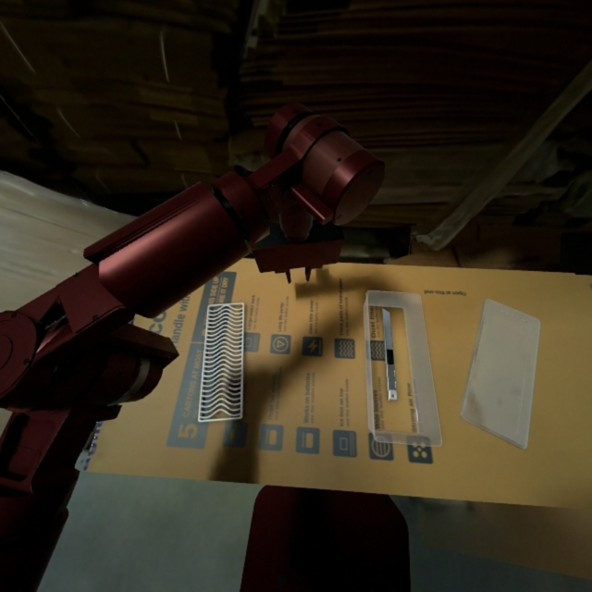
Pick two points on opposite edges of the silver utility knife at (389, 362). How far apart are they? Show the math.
True size: about 19.4 cm
Endpoints: (385, 310), (392, 400)
Size in pixels = sqrt((392 - 385)^2 + (400 - 310)^2) = 90 px
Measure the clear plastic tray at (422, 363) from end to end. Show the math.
True size: about 29.2 cm
Endpoints: (398, 292), (405, 444)
Size in pixels = sqrt((405 - 398)^2 + (444 - 292)^2) = 152 px
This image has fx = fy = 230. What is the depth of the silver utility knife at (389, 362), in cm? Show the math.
Distance = focal length * true size / size in pixels = 230 * 19.4 / 90 = 49.6 cm
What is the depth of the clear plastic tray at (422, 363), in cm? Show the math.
Distance = focal length * true size / size in pixels = 230 * 29.2 / 152 = 44.2 cm
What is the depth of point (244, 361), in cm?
50.5
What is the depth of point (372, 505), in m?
0.849
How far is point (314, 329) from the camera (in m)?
0.532
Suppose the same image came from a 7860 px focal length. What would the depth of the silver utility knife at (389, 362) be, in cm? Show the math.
Distance = focal length * true size / size in pixels = 7860 * 19.4 / 90 = 1694.3 cm
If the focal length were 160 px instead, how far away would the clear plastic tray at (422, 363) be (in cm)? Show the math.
Distance = focal length * true size / size in pixels = 160 * 29.2 / 152 = 30.7 cm
